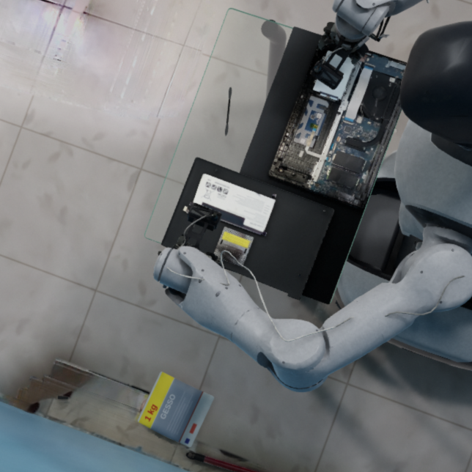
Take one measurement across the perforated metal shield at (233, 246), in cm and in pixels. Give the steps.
Actual span ≈ 7.7 cm
Opposite edges: (219, 240), (248, 252)
Span in pixels = √((248 - 219)² + (252 - 240)²) = 31 px
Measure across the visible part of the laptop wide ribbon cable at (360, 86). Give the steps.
Actual span ≈ 14.0 cm
Opposite edges: (348, 120), (368, 66)
Span in pixels = √((368 - 348)² + (120 - 66)²) = 58 px
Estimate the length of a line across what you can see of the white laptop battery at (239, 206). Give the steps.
Actual span ≈ 19.2 cm
Opposite edges: (195, 193), (270, 215)
Span in pixels = √((270 - 195)² + (215 - 193)²) = 78 px
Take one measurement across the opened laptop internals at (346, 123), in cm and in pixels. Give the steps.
Actual span ≈ 24.6 cm
Opposite edges: (295, 104), (389, 140)
Span in pixels = √((389 - 295)² + (140 - 104)²) = 101 px
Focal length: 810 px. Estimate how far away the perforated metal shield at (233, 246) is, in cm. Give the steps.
Depth = focal length · actual span / span in pixels = 810 · 7.7 / 31 = 201.2 cm
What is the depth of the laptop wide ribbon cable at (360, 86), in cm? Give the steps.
Depth = focal length · actual span / span in pixels = 810 · 14.0 / 58 = 195.5 cm
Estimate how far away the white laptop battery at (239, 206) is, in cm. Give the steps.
Depth = focal length · actual span / span in pixels = 810 · 19.2 / 78 = 199.4 cm
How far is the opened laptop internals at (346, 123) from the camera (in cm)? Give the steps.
Depth = focal length · actual span / span in pixels = 810 · 24.6 / 101 = 197.3 cm
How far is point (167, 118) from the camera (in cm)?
281.2
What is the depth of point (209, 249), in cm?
201.4
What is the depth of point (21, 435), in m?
2.380
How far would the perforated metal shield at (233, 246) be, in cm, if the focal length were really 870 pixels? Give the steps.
Depth = focal length · actual span / span in pixels = 870 · 7.7 / 31 = 216.1 cm
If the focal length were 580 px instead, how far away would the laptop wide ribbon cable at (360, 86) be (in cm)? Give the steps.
Depth = focal length · actual span / span in pixels = 580 · 14.0 / 58 = 140.0 cm
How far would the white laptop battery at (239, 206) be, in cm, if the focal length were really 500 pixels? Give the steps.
Depth = focal length · actual span / span in pixels = 500 · 19.2 / 78 = 123.1 cm
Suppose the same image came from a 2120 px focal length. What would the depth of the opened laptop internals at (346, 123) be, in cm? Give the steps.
Depth = focal length · actual span / span in pixels = 2120 · 24.6 / 101 = 516.4 cm
